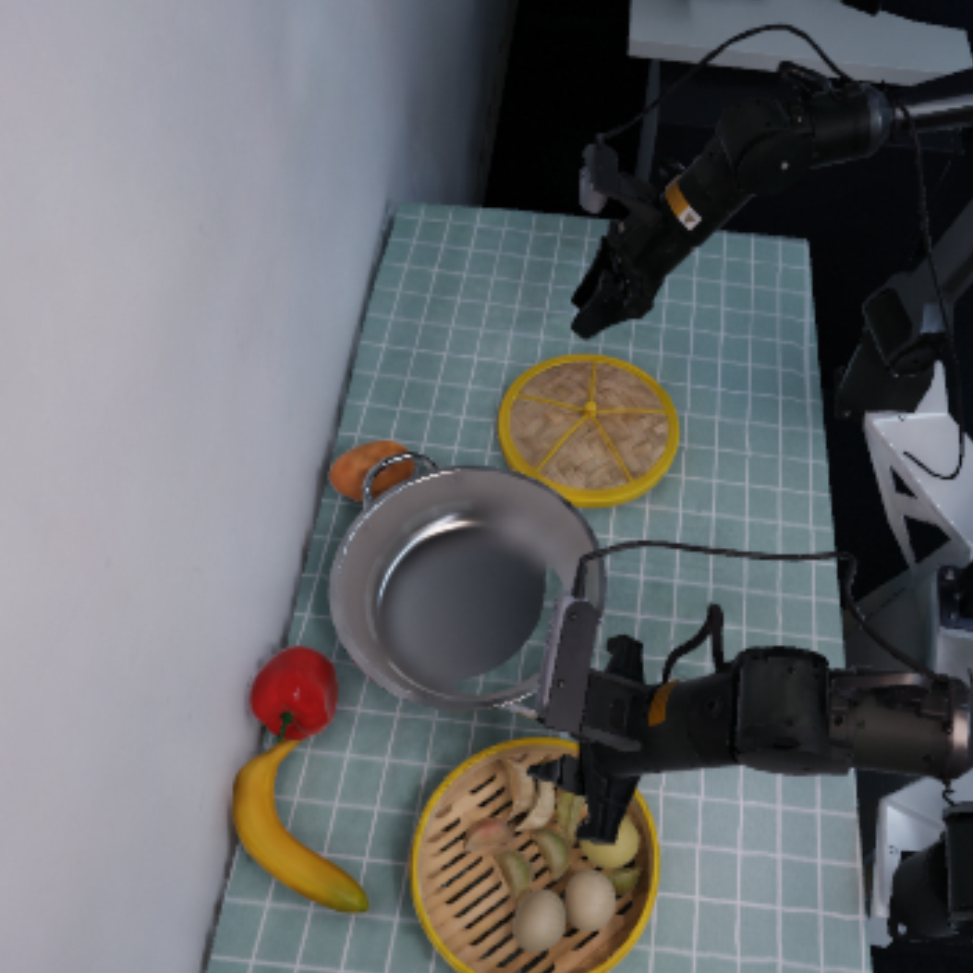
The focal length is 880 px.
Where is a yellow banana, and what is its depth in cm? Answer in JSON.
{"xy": [253, 816], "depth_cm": 80.2}
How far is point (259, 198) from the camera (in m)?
0.773
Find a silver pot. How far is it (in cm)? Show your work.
Location: (456, 583)
Opposite edges: (341, 540), (540, 615)
Span in pixels = sqrt((540 - 341)**2 + (615 - 540)**2) = 213 px
True span ~ 22.4 cm
Depth = focal length * true span / span in pixels = 880 * 22.4 / 213 = 92.5 cm
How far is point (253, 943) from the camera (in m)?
0.786
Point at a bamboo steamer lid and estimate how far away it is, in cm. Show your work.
Location: (589, 422)
Opposite edges: (513, 384), (667, 471)
Span in pixels = sqrt((667 - 513)**2 + (471 - 384)**2) = 177 px
True span ~ 22.1 cm
Depth = focal length * true span / span in pixels = 880 * 22.1 / 177 = 109.9 cm
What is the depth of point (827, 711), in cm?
48.0
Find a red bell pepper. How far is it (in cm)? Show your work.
Location: (306, 702)
Opposite edges: (266, 724), (329, 661)
Span in pixels = sqrt((329 - 266)**2 + (724 - 661)**2) = 89 px
True span ~ 8.4 cm
Depth = focal length * true span / span in pixels = 880 * 8.4 / 89 = 83.1 cm
